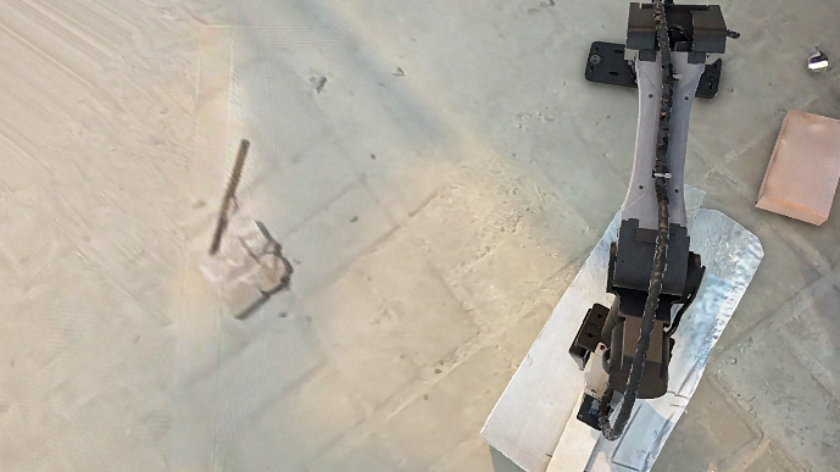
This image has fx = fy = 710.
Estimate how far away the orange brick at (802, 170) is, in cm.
102.4
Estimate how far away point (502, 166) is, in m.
1.141
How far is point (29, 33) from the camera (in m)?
1.510
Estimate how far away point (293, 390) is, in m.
1.094
